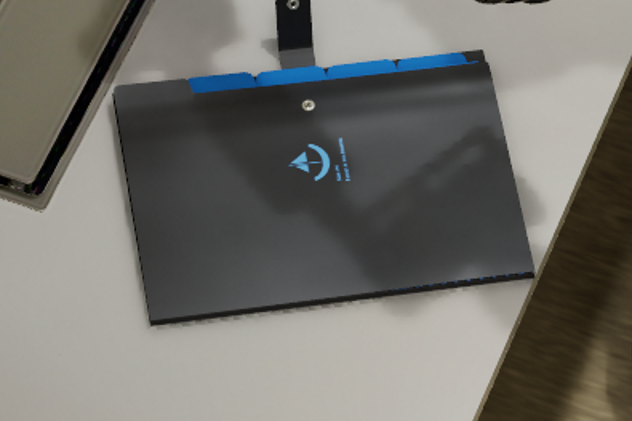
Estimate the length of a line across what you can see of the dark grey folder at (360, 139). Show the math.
Real size ≈ 33.3 cm
Edge pixels: (124, 169), (502, 122)
Apparent size = sqrt((502 - 124)^2 + (169 - 122)^2) = 381 px
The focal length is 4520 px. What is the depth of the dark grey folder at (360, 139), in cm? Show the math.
Distance from the camera = focal length * real size / apparent size = 4520 * 33.3 / 381 = 395.1 cm
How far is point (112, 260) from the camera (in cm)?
386.0
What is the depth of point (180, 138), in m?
3.919
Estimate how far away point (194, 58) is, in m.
3.993
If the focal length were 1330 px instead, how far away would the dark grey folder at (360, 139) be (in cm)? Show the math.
Distance from the camera = focal length * real size / apparent size = 1330 * 33.3 / 381 = 116.2 cm
